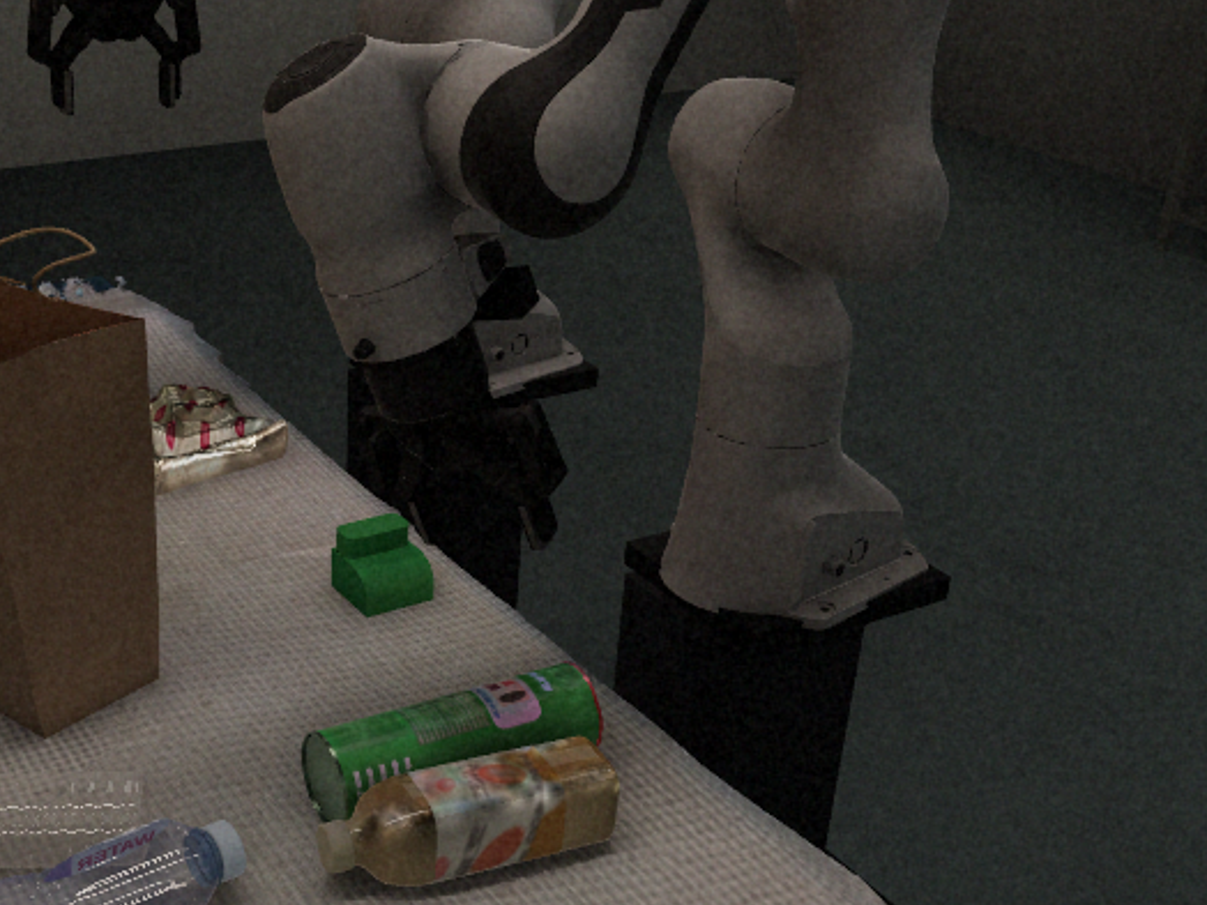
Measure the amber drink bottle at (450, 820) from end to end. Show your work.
Actual size ≈ 17.4 cm
Opposite edges: (352, 842), (619, 783)
Size in pixels = √((619 - 352)² + (842 - 783)²) = 273 px
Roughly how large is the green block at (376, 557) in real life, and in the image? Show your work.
Actual size ≈ 7.9 cm
Opposite edges: (367, 518), (390, 612)
Size in pixels = √((390 - 367)² + (612 - 518)²) = 97 px
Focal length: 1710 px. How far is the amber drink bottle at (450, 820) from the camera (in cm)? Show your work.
Distance from the camera = focal length · actual size / size in pixels = 1710 · 17.4 / 273 = 109.0 cm
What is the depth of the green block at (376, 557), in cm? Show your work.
Distance from the camera = focal length · actual size / size in pixels = 1710 · 7.9 / 97 = 139.3 cm
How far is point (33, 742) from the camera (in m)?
1.190
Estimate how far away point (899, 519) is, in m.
1.386
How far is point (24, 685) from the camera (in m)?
1.175
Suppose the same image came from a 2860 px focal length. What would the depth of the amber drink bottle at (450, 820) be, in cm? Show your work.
Distance from the camera = focal length · actual size / size in pixels = 2860 · 17.4 / 273 = 182.3 cm
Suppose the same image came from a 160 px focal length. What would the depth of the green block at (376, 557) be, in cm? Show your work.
Distance from the camera = focal length · actual size / size in pixels = 160 · 7.9 / 97 = 13.0 cm
